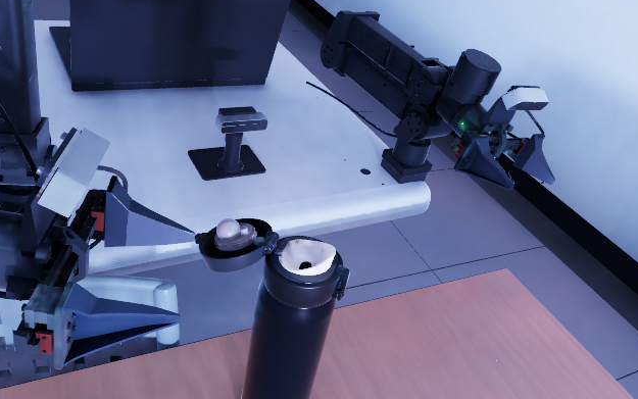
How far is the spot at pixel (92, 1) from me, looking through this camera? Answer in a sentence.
The distance from the camera to the spot at pixel (92, 1) is 0.878 meters.
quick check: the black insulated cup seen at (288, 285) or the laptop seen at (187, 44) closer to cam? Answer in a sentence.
Between the laptop seen at (187, 44) and the black insulated cup seen at (288, 285), the nearer to the camera turns out to be the black insulated cup.
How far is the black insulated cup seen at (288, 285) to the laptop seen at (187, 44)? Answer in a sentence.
Taking depth into account, the black insulated cup seen at (288, 285) and the laptop seen at (187, 44) are 0.730 meters apart.
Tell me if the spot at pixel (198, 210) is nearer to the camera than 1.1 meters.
yes
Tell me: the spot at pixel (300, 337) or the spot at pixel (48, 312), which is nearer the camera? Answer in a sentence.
Between the spot at pixel (300, 337) and the spot at pixel (48, 312), the one more in the foreground is the spot at pixel (48, 312).
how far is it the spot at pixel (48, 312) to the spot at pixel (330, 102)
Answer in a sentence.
The 3D distance between the spot at pixel (48, 312) and the spot at pixel (330, 102) comes to 0.896 meters.
